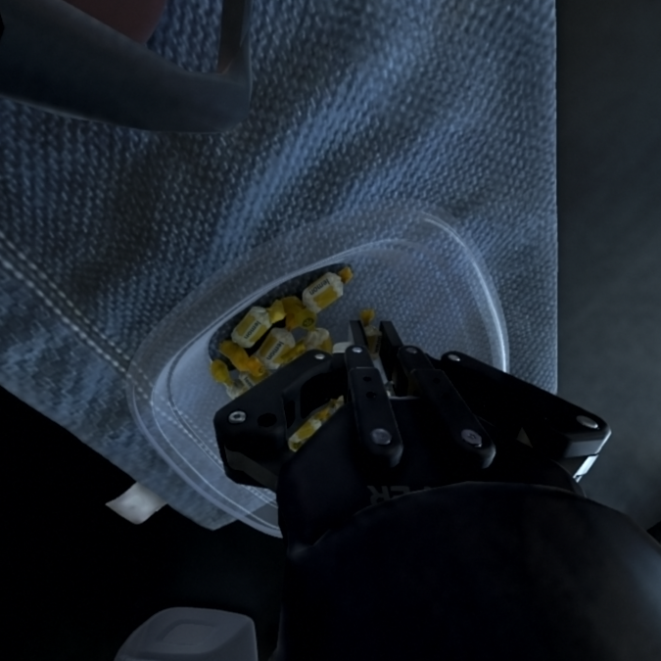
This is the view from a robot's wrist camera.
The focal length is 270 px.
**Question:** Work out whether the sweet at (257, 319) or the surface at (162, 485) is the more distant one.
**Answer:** surface at (162, 485)

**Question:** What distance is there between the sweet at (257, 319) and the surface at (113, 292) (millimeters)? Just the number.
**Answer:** 75

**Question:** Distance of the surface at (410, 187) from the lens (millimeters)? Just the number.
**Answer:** 149

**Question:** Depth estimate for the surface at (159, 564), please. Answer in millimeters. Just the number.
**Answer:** 260

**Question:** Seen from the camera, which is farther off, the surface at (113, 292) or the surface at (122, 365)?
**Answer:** surface at (122, 365)

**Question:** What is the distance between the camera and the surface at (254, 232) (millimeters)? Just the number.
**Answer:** 142

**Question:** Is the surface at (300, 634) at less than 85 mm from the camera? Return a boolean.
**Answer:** true

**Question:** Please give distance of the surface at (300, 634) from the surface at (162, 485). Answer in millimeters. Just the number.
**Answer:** 220

